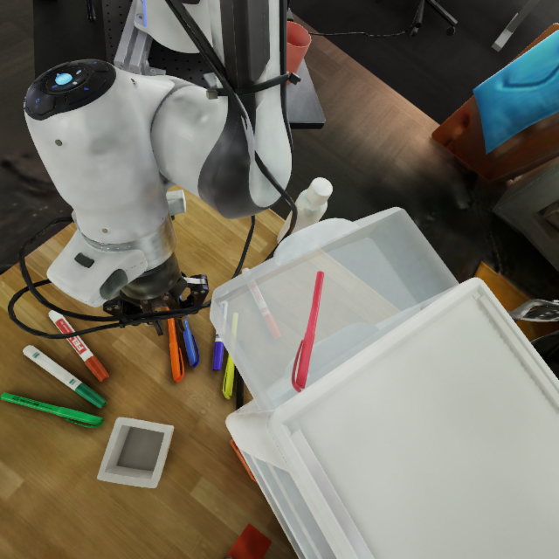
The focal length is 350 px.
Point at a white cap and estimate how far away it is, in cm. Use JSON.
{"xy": [317, 197], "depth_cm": 52.4}
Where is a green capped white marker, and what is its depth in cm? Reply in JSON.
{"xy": [51, 365], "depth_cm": 49.3}
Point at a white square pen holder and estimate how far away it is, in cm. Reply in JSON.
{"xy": [147, 444], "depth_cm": 49.3}
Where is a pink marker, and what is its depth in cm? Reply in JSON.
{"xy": [319, 286], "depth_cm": 40.0}
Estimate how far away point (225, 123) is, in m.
0.274
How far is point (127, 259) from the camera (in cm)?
34.2
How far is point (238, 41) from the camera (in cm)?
23.7
